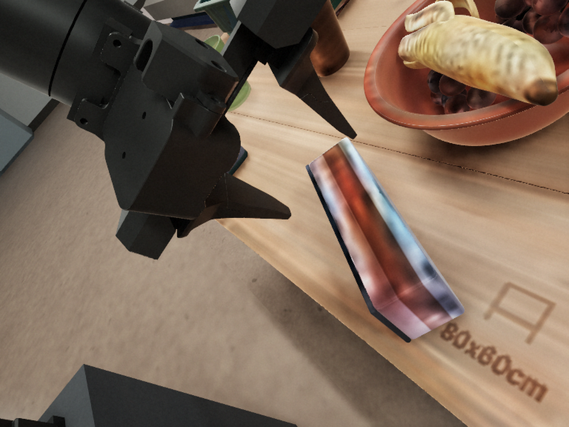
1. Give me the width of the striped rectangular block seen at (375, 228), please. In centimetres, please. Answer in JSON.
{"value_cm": 4.4}
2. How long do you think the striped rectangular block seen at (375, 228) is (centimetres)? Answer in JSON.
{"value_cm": 14.2}
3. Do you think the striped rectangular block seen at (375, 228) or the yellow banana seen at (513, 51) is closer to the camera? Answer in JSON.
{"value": "yellow banana"}
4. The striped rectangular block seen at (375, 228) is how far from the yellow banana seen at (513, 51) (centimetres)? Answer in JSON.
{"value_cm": 11.2}
